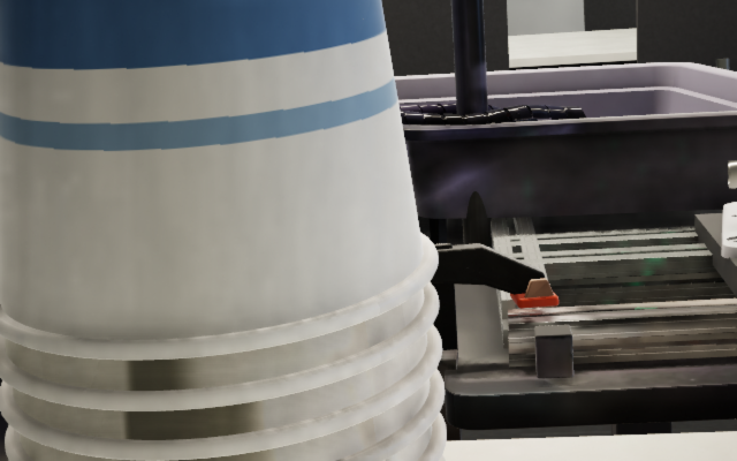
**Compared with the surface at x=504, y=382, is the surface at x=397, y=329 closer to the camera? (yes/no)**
Yes.

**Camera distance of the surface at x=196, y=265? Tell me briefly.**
Estimated at 22.6 centimeters.

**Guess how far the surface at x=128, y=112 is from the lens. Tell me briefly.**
I'd estimate 22.3 centimeters.

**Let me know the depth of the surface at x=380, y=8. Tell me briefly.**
It's roughly 25.0 centimeters from the lens.

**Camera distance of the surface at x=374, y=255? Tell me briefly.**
That's 24.2 centimeters.

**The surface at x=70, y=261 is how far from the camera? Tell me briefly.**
The surface at x=70, y=261 sits about 23.1 centimeters away.

